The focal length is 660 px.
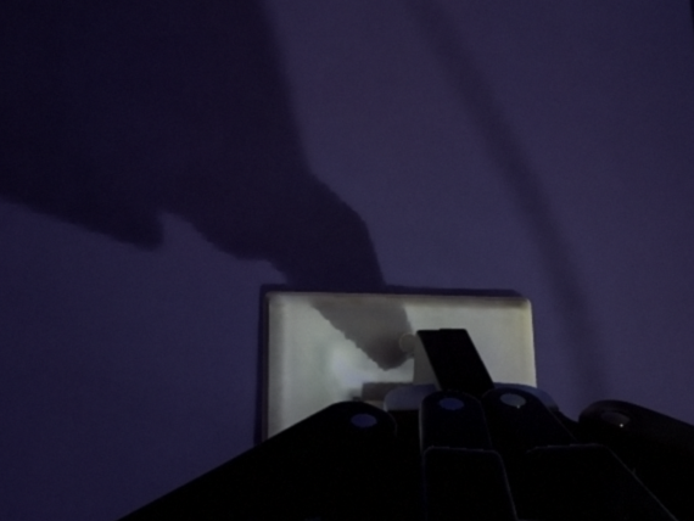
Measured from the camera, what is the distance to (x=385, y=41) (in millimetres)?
202

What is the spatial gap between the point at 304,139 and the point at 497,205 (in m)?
0.06

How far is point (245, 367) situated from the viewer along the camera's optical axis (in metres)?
0.17

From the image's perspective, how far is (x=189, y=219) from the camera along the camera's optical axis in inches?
7.00

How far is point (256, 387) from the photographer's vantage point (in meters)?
0.17

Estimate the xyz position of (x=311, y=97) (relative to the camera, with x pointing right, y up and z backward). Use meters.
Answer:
(-0.011, 0.048, -0.193)

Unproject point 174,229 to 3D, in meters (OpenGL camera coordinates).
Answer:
(-0.047, 0.008, -0.176)

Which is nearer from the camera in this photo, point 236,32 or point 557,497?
point 557,497

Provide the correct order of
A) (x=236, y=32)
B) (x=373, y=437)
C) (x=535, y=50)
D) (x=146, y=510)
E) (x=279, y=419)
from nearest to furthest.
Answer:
(x=146, y=510), (x=373, y=437), (x=279, y=419), (x=236, y=32), (x=535, y=50)

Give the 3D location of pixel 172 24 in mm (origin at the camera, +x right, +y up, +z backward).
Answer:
(-50, 67, -186)

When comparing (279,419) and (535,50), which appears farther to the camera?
(535,50)

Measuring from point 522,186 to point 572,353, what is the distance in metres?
0.05

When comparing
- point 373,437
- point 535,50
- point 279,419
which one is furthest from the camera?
point 535,50

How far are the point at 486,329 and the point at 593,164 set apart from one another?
0.07 metres

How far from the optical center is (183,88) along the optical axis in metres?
0.18

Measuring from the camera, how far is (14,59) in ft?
0.57

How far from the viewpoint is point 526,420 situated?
0.384 ft

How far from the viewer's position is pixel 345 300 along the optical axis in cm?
18.1

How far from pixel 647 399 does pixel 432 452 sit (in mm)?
129

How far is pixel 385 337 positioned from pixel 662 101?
0.417 feet

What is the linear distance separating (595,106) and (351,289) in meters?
0.10

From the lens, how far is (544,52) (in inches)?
8.47

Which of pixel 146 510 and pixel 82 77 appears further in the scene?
pixel 82 77
